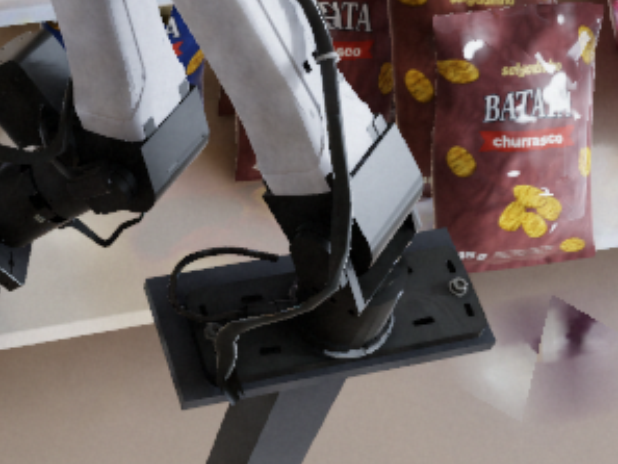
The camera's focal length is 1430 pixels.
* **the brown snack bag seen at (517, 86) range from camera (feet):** 4.6
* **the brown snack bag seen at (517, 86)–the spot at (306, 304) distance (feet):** 2.1
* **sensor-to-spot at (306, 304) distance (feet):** 2.7
